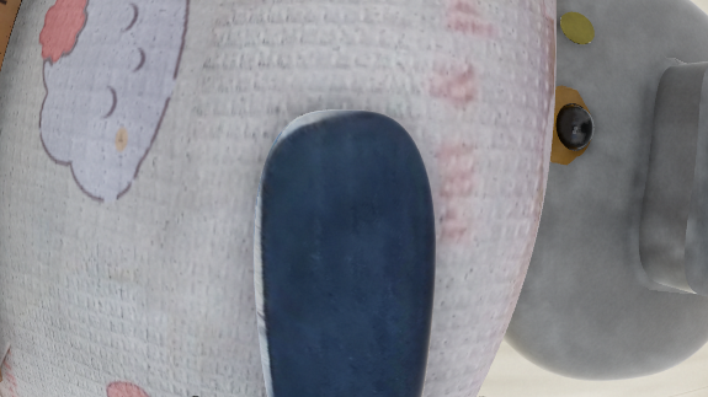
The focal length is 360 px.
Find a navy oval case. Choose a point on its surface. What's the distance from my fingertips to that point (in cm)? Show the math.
Where the fingertips would meet: at (338, 386), depth ≈ 10.7 cm
Navy oval case: at (329, 230), depth ≈ 11.3 cm
Forward = object depth − fingertip depth = 11.3 − 10.7 = 0.6 cm
Right of the fingertips ≈ -0.3 cm
Down from the fingertips ≈ -5.2 cm
Total distance = √(forward² + right² + down²) = √(0.6² + (-0.3)² + (-5.2)²) = 5.2 cm
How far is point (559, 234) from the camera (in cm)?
28.6
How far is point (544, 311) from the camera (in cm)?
29.9
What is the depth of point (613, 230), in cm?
28.0
